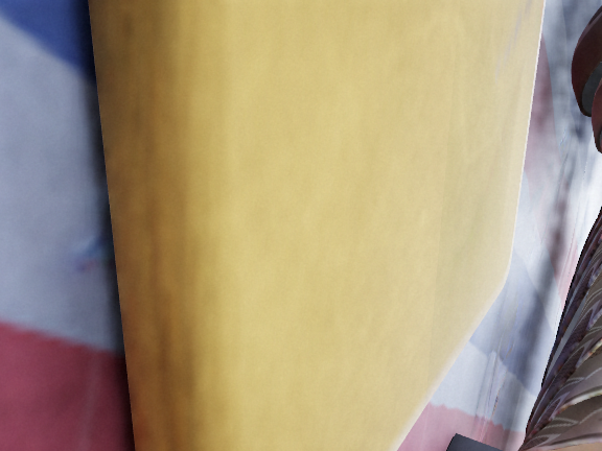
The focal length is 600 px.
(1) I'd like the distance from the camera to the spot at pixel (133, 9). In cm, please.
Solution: 9.0
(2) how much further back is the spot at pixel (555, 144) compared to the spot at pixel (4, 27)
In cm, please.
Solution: 37.4
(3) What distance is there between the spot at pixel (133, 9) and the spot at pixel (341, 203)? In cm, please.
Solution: 6.0
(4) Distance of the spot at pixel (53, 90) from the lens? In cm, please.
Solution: 9.9
